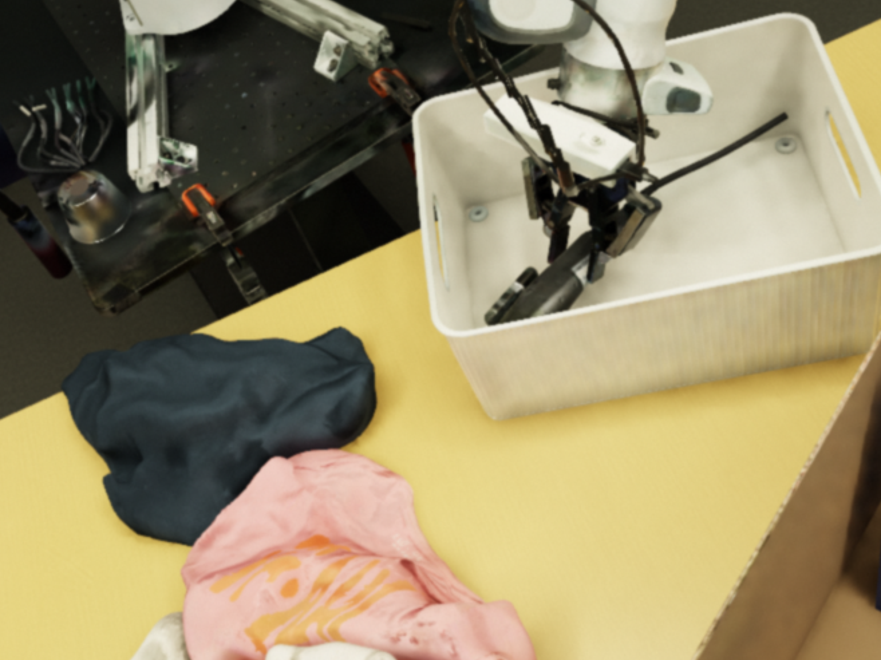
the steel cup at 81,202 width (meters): 0.085
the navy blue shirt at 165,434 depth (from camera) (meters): 1.151
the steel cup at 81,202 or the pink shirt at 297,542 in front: pink shirt
